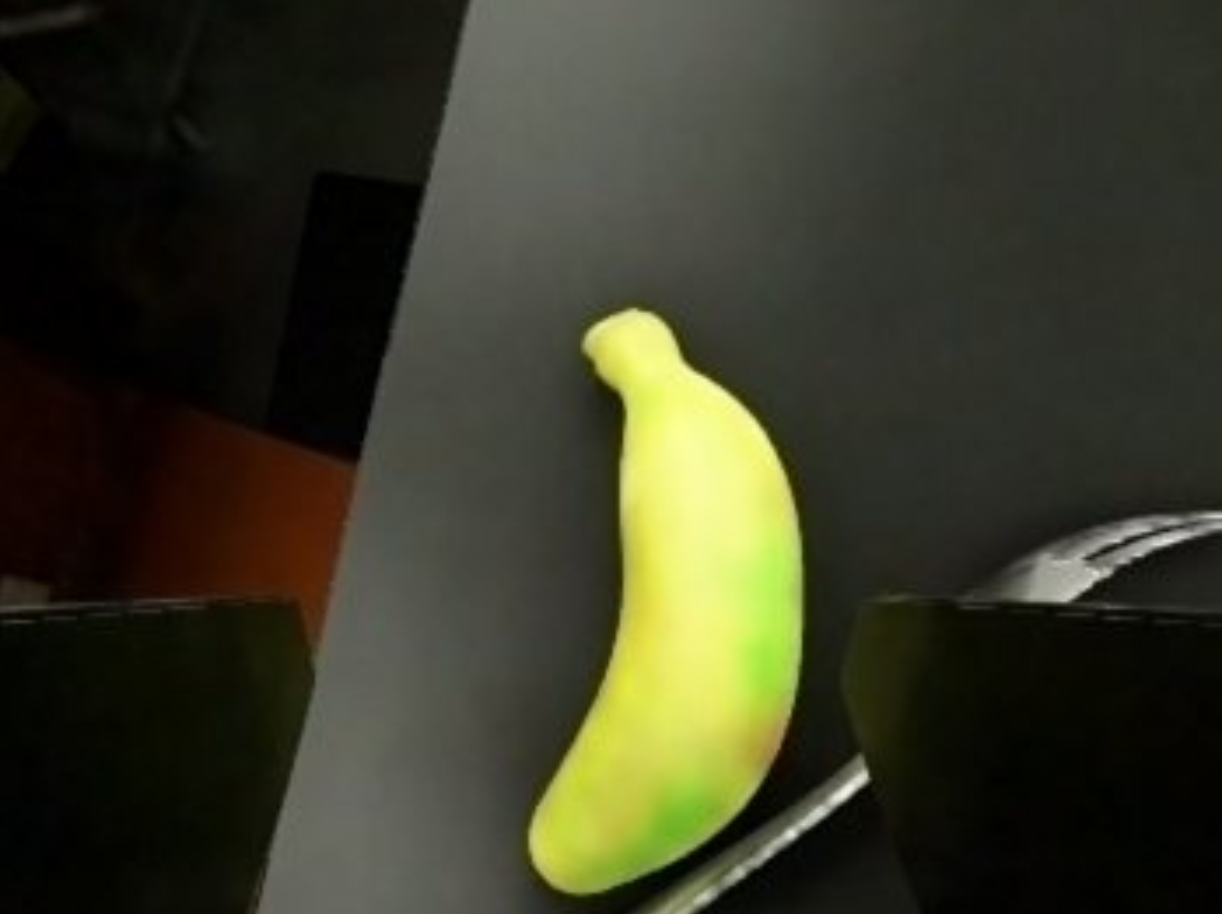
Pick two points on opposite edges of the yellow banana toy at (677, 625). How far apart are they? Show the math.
True size: about 7.6 cm
Edges: (651, 871), (704, 378)
Size in pixels = sqrt((704 - 651)^2 + (871 - 378)^2) = 496 px
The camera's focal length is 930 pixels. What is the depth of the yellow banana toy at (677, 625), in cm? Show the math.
Depth = focal length * true size / size in pixels = 930 * 7.6 / 496 = 14.2 cm
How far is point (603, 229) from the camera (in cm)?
18.0
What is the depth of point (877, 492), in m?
0.168
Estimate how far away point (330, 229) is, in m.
0.996
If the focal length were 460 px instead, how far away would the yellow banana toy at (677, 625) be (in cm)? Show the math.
Depth = focal length * true size / size in pixels = 460 * 7.6 / 496 = 7.0 cm
